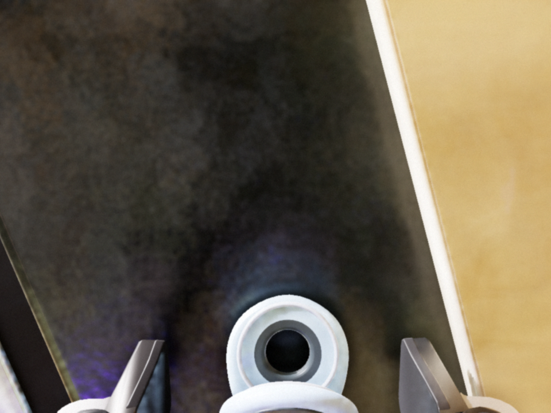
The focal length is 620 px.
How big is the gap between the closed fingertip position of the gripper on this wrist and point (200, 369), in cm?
2.5

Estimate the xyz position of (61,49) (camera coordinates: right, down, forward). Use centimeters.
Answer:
(-5.4, -4.0, 15.7)

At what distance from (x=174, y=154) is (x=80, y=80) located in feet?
0.10

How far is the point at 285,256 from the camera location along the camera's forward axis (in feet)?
0.56

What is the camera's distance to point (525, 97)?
14.2cm

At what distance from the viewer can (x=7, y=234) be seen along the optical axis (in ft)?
0.55

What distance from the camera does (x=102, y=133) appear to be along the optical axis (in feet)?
0.53

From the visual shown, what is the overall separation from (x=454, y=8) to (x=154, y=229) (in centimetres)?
9.4

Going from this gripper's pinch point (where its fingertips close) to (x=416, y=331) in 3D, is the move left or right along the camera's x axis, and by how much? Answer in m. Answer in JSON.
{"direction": "right", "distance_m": 0.038}

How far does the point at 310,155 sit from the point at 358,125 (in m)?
0.01

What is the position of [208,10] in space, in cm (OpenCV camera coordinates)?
(-1.7, -4.9, 15.4)

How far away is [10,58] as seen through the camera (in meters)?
0.16

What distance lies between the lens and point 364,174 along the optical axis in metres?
0.17

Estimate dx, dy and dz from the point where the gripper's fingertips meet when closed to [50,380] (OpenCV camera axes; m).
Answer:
(-0.070, 0.009, 0.013)

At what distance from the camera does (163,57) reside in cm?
15.7

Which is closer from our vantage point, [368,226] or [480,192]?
[480,192]

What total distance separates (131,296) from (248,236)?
38mm

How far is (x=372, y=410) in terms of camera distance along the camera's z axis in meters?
0.18

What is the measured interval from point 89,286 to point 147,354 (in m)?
0.03

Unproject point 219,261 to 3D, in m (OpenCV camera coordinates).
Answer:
(-0.015, 0.015, 0.171)

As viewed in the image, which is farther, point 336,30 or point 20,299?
point 20,299

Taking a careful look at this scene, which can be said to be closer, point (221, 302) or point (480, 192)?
point (480, 192)

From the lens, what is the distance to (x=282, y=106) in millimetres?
160

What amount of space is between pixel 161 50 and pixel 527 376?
0.13 meters
